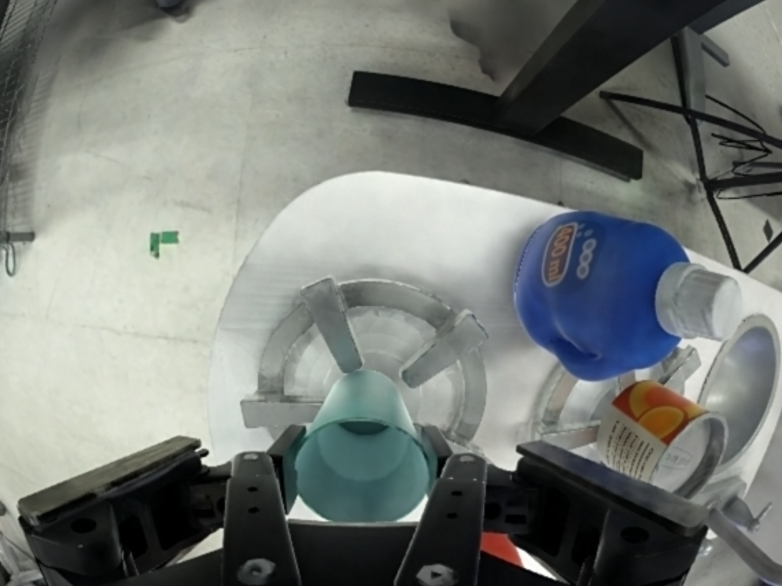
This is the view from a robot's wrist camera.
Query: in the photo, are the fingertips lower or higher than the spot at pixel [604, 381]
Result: Lower.
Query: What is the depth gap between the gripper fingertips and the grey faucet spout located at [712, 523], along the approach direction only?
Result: 57 mm.
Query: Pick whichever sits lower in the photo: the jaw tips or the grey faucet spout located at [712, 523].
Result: The grey faucet spout located at [712, 523].
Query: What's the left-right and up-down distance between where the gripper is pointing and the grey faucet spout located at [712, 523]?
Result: 334 mm right, 146 mm down.
